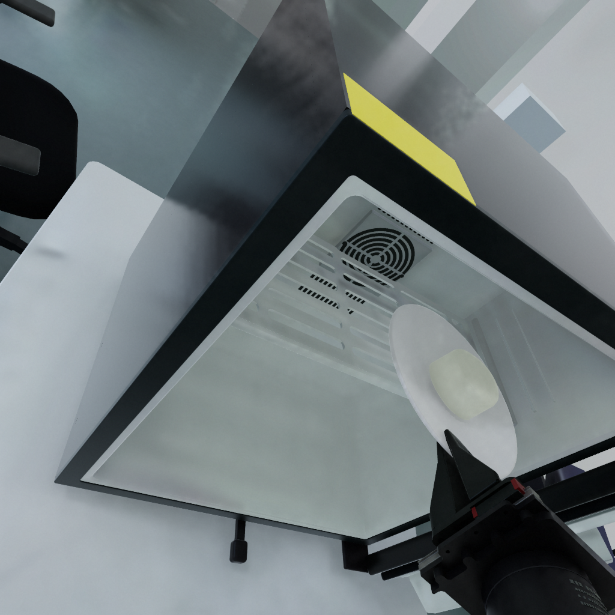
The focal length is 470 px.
Depth check: which is nearer the camera, the spot at (475, 98) or the pale cream rounded block near (458, 383)? The pale cream rounded block near (458, 383), by the look of it.
The white slotted shelf near (268, 331) nearer to the lens than the spot at (342, 194)? No.
Work out how far the white slotted shelf near (268, 331) is from the pale cream rounded block near (458, 383). Answer in meters. It's about 0.156 metres.
What's the z-distance of the spot at (391, 519) from the camera in meters? About 0.613 metres from the camera.
